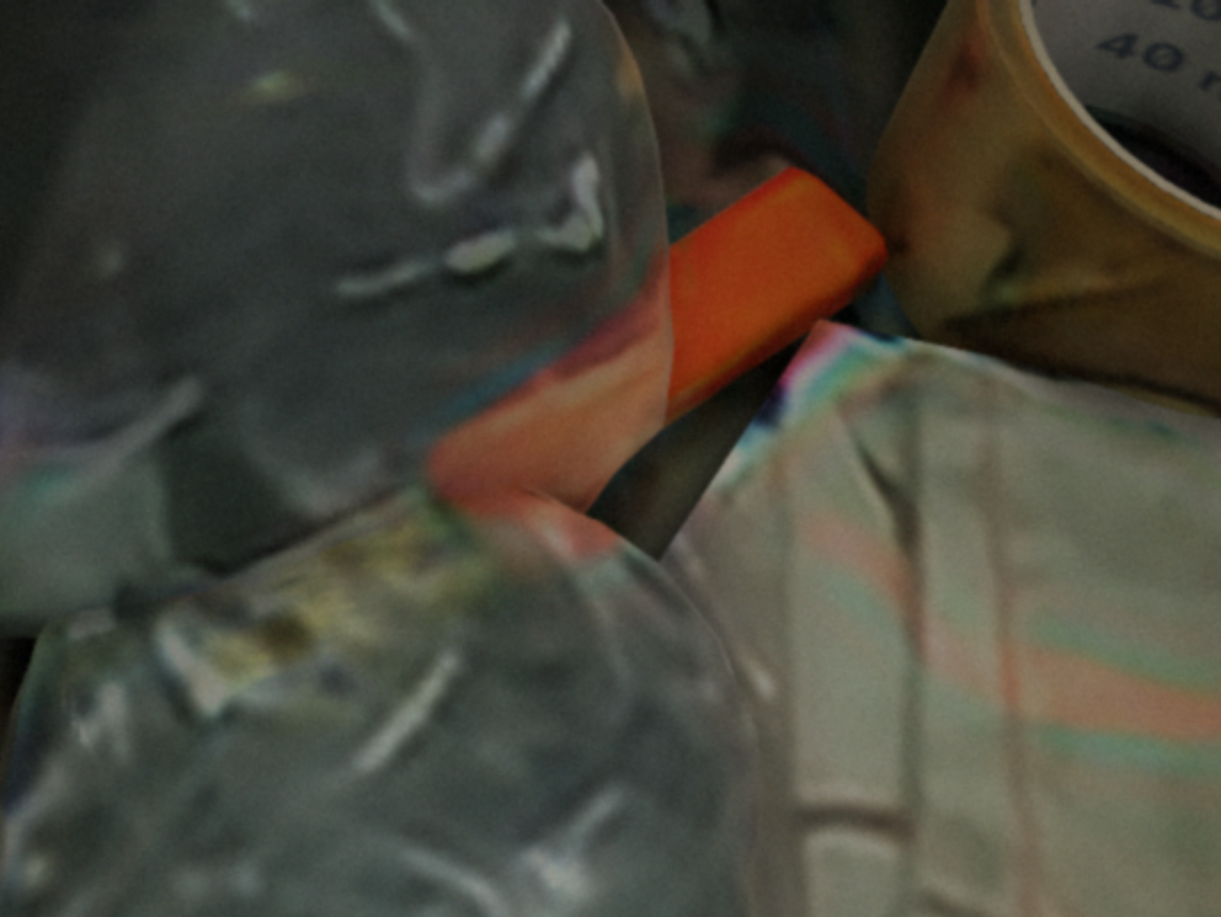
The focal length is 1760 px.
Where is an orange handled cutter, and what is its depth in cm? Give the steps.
Position in the image: (735, 284)
Edges: (702, 226), (783, 347)
Span in the image = √((783 − 702)² + (347 − 226)²) = 146 px
True span ≈ 2.2 cm
Depth = focal length × true span ÷ span in the image = 1760 × 2.2 ÷ 146 = 26.5 cm
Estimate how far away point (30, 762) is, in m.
0.191
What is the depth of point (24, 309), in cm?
19.5
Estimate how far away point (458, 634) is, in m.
0.212
